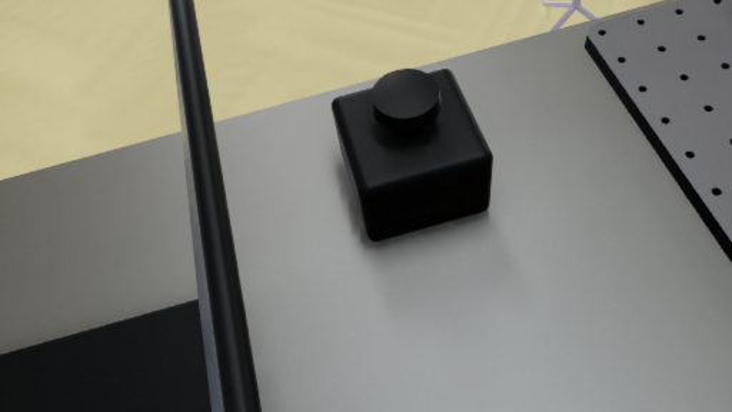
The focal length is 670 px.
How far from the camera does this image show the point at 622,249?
0.396 m

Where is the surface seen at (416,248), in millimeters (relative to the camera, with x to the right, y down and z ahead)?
(31, 26, 412)

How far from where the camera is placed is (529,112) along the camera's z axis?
1.522 ft

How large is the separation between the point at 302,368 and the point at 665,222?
234 mm

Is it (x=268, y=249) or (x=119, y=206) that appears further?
(x=119, y=206)

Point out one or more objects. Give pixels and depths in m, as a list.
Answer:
- emergency stop box (448, 165): 0.373 m

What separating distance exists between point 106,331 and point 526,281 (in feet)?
0.806

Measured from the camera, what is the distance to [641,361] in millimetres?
357

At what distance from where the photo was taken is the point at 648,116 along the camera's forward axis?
435 millimetres

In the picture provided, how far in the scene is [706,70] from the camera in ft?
1.481

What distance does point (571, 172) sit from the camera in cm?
43.2

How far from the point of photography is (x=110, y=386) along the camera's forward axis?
0.363m

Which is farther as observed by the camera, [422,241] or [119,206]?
[119,206]

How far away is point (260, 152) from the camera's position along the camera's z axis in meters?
0.470

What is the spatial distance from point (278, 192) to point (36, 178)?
18.2 centimetres

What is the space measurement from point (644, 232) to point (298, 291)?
0.696ft

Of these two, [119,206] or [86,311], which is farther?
[119,206]

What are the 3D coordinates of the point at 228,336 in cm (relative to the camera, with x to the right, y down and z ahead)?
(-2.7, 2.6, 13.1)
